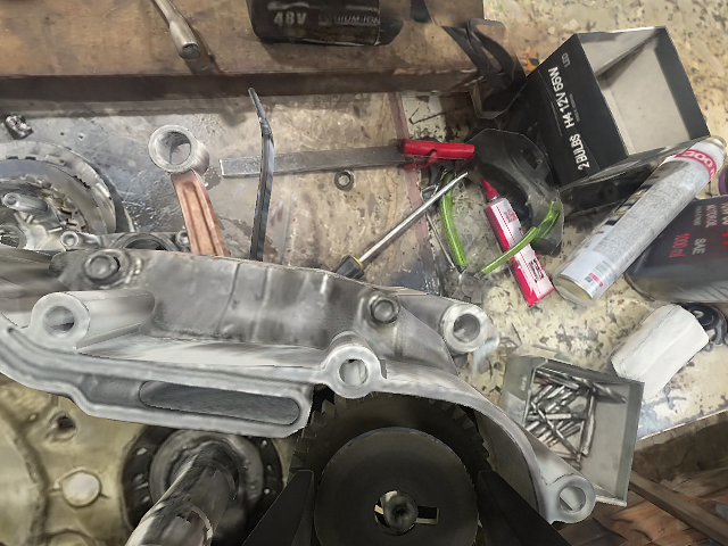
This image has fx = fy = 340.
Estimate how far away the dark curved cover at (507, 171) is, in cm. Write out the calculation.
True span ≈ 11.5 cm
Edges: (474, 137), (562, 228)
Apparent span = √((562 - 474)² + (228 - 137)²) = 127 px
Depth = focal length × true span / apparent span = 340 × 11.5 / 127 = 30.8 cm
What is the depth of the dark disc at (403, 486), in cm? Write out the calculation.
True span ≈ 4.1 cm
Edges: (317, 486), (474, 486)
Apparent span = 474 - 317 = 157 px
Depth = focal length × true span / apparent span = 340 × 4.1 / 157 = 8.9 cm
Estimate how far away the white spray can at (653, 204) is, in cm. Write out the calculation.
True span ≈ 20.8 cm
Edges: (566, 297), (719, 136)
Apparent span = √((719 - 566)² + (297 - 136)²) = 222 px
Depth = focal length × true span / apparent span = 340 × 20.8 / 222 = 31.9 cm
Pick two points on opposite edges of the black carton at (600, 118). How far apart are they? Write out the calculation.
True span ≈ 11.5 cm
Edges: (568, 38), (622, 173)
Apparent span = √((622 - 568)² + (173 - 38)²) = 145 px
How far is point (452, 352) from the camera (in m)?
0.128
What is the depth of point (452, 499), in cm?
8.8
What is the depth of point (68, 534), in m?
0.103
